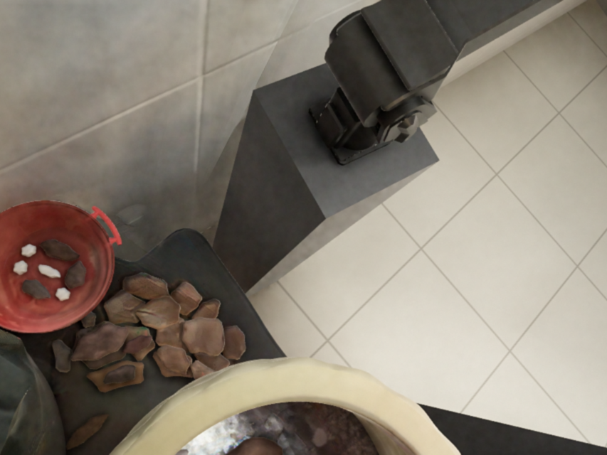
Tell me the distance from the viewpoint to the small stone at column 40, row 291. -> 50.2 cm
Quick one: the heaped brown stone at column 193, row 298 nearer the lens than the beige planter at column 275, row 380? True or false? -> False
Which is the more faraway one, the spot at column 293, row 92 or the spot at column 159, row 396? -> The spot at column 159, row 396
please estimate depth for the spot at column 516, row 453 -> 50.3 cm
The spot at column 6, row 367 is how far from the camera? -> 32.2 cm
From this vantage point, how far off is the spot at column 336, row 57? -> 32.6 cm
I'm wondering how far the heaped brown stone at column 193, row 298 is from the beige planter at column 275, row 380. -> 28.7 cm
